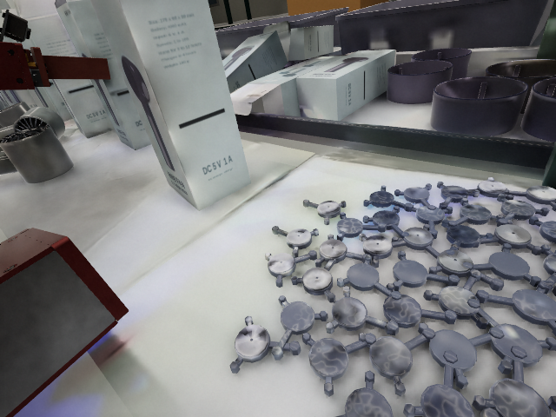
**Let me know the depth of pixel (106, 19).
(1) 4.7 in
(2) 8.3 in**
2

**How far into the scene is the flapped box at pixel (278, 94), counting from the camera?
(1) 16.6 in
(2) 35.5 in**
1

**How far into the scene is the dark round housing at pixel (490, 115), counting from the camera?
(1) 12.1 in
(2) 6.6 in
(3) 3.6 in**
1

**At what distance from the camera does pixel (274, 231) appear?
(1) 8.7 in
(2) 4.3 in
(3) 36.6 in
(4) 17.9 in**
1

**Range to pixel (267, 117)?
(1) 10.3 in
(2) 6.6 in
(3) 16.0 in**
3

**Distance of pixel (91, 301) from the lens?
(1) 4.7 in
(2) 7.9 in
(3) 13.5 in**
1

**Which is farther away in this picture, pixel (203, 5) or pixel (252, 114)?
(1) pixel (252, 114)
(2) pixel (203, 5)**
1

